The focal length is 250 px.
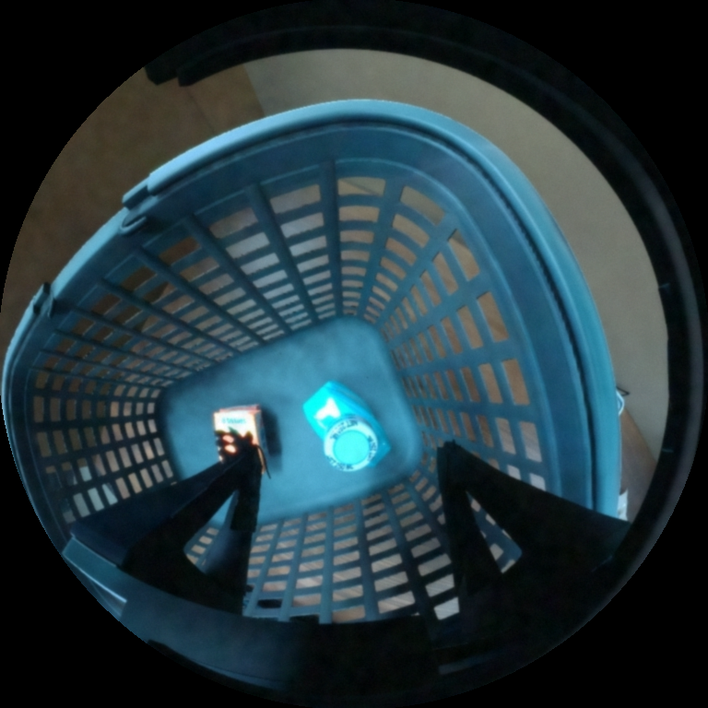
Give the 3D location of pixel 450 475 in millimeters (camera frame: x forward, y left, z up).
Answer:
(80, -36, -46)

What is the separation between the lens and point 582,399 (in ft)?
0.22

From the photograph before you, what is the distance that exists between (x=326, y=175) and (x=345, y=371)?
0.781ft

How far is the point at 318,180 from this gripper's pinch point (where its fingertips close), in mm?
134

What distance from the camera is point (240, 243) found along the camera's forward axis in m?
0.35

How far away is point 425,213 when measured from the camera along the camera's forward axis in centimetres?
35.7

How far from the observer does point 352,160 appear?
95 mm

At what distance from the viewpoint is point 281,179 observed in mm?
94

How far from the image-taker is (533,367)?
8.8cm

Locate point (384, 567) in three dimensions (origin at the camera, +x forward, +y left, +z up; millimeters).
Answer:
(301, -52, -359)

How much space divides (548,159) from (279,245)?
279 mm

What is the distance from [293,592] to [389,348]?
27.9 centimetres

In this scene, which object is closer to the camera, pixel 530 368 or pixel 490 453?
pixel 530 368

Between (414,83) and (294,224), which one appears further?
(294,224)

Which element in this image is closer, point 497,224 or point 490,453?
point 497,224

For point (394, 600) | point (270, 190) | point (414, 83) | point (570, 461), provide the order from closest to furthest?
point (570, 461) < point (270, 190) < point (414, 83) < point (394, 600)

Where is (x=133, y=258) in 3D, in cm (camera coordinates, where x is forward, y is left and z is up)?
(8.8, 12.1, 5.2)

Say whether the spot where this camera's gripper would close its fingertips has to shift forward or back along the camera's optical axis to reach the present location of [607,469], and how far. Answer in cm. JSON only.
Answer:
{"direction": "back", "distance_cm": 4.0}

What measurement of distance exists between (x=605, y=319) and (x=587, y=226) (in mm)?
186

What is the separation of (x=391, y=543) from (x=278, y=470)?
0.712 ft

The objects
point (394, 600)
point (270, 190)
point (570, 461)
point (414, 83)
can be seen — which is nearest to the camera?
point (570, 461)

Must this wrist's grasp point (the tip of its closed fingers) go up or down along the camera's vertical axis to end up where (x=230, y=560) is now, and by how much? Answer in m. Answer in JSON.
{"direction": "down", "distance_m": 0.029}

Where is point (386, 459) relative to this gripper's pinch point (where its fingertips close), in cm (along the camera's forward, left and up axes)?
(20.5, -4.5, -9.4)

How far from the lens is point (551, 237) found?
0.06m

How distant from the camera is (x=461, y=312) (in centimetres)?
35.0

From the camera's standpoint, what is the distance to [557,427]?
80 mm

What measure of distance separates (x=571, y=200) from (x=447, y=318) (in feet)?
0.81
